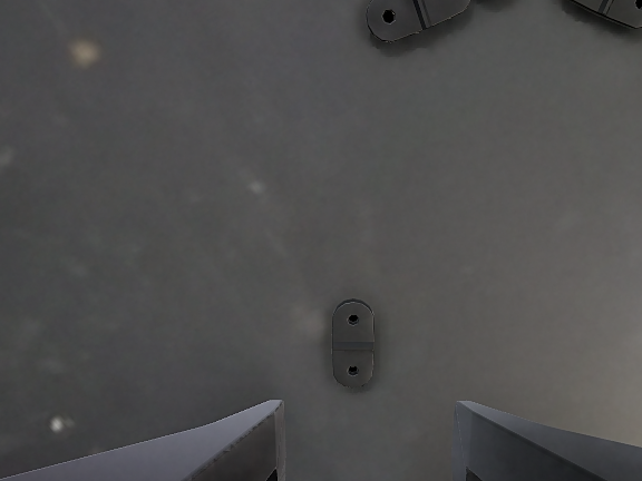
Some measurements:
Q: Is the gripper pointing at pixel (558, 153) tightly enough, meaning within 3.1 centimetres?
A: No.
Q: Please give the horizontal and the vertical move that line up the jaws with pixel (129, 108). A rough figure will do. Write numbers in words.
A: Left by five centimetres, then up by five centimetres.
Q: If the hand keeps moving straight where it points, how far until the fingertips are level with pixel (99, 350)? A rough figure will do. Write numbers in words.
A: Four centimetres.
Q: How far left or right of the fingertips is pixel (99, 350)? A rough figure will do. Write numbers in words.
A: Left by six centimetres.
Q: How far forward, along the gripper's axis, is pixel (129, 108) from the tips of the jaws? A rough figure will do. Write numbers in words.
A: Four centimetres.
Q: gripper pushed 2 centimetres where it points... still short of pixel (558, 153)?
A: Yes.
